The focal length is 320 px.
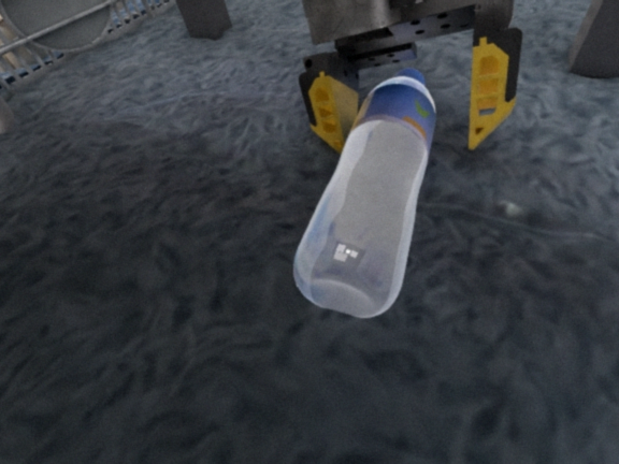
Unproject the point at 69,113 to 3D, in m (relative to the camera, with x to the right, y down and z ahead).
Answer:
(-0.252, -0.126, 0.367)

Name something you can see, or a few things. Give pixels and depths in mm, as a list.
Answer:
- empty clear bottle (372, 176): 172 mm
- grey plastic crate (55, 28): 425 mm

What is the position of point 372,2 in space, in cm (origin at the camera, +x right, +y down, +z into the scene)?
(3.0, -10.5, 14.5)

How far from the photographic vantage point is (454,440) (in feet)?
0.431

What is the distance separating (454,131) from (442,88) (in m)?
0.061

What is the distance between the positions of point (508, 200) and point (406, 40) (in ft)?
0.446

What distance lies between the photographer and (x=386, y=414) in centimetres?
14.5

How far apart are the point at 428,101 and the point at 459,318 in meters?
0.153

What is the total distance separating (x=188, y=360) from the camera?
6.90 inches

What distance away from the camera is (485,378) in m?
0.141

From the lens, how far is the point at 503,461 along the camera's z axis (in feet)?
0.406

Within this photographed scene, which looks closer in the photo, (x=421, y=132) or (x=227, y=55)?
(x=421, y=132)

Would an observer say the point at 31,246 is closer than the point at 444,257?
No

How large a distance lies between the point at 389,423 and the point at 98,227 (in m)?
0.236

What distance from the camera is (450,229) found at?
0.202 m

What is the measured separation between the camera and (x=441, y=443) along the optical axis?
0.433 ft

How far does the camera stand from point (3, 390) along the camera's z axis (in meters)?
0.180

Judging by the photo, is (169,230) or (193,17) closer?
(169,230)
